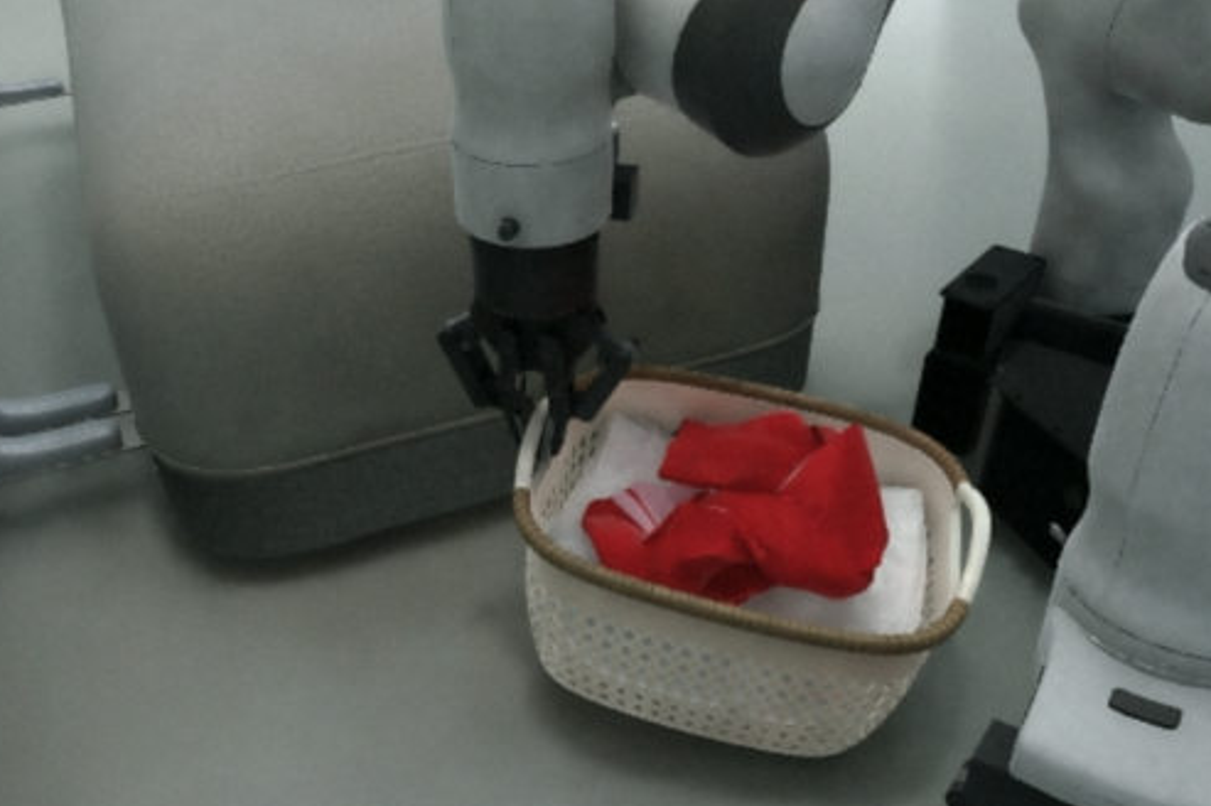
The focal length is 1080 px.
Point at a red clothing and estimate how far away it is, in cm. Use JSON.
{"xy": [821, 485], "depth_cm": 64.3}
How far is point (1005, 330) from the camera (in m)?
0.899
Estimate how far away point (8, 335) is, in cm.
124.3
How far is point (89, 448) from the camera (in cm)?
95.2
